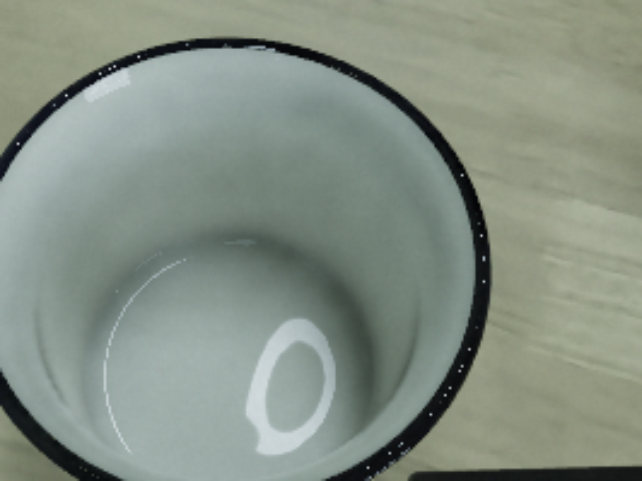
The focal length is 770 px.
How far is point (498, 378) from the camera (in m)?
0.224
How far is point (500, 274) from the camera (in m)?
0.233
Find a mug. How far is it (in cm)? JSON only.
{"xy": [172, 221], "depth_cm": 21.2}
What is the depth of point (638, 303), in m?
0.231
